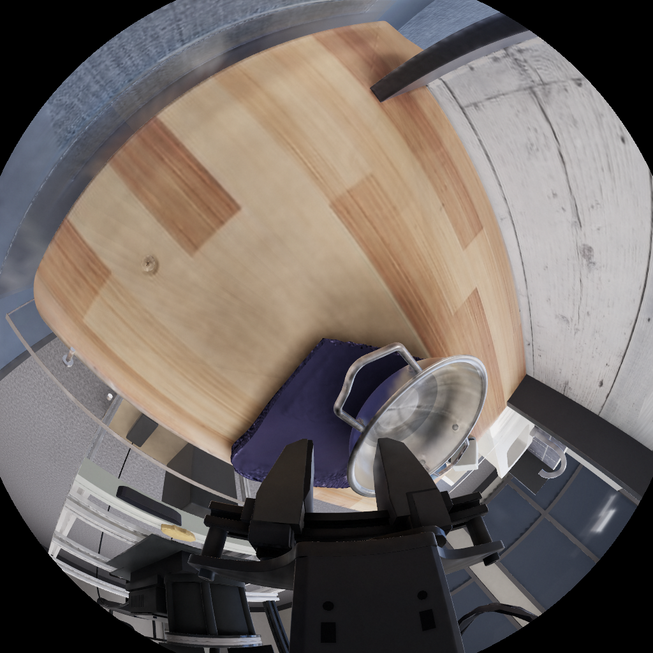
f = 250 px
For the silver pot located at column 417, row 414 versus point column 357, row 97, the item nearer the tool tip is the silver pot.
In the end effector's own frame, reaching point column 486, row 268 takes a move of 11.0 cm to the right, 7.7 cm up and 7.7 cm forward.
To line the gripper up with point column 386, row 359, it needs to move 2.4 cm to the right.
Point column 386, row 359 lies at roughly 12.9 cm from the camera.
